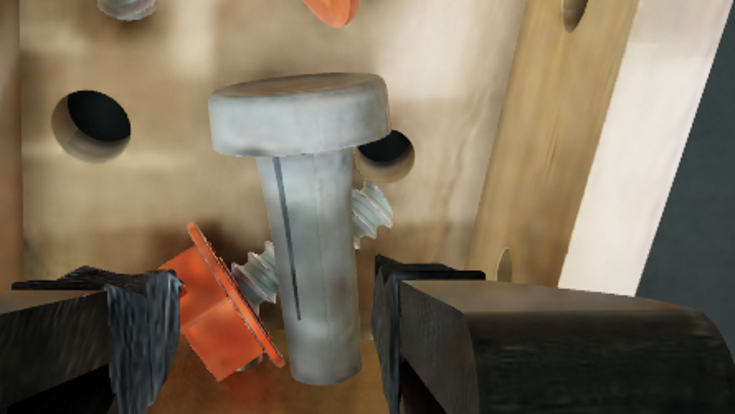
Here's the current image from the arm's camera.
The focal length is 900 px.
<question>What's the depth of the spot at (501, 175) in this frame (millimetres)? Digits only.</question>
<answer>172</answer>
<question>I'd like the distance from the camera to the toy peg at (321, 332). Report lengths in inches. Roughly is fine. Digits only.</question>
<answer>6</answer>
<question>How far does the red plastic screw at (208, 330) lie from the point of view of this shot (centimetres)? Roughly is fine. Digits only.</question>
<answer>16</answer>
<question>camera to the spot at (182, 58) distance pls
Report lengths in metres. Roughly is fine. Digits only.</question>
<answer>0.17</answer>
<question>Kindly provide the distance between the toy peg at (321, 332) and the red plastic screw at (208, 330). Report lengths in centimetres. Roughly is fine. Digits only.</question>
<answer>2</answer>
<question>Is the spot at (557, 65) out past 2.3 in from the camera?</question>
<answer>yes</answer>
